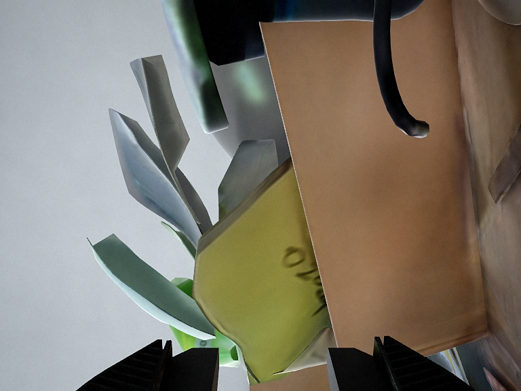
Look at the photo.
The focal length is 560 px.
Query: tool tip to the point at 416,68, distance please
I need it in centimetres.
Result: 20.8 cm
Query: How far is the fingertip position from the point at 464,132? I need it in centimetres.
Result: 22.2 cm
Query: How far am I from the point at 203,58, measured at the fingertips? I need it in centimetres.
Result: 10.6 cm
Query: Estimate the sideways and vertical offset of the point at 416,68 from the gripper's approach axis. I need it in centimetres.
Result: 8.7 cm to the right; 7.8 cm up
